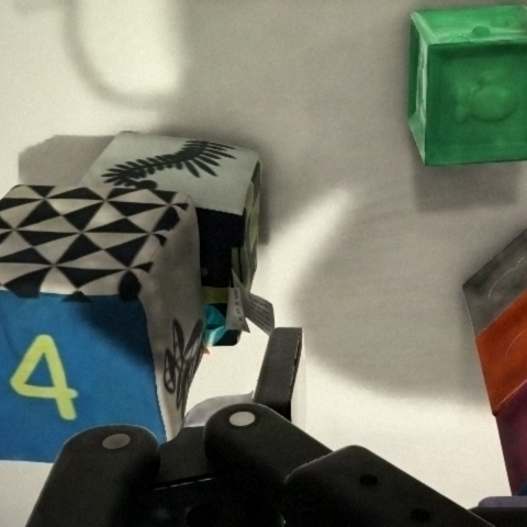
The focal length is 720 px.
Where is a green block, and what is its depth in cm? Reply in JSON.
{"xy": [485, 66], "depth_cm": 29.7}
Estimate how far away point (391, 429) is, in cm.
46.6
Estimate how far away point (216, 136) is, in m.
0.37
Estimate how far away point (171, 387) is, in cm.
26.4
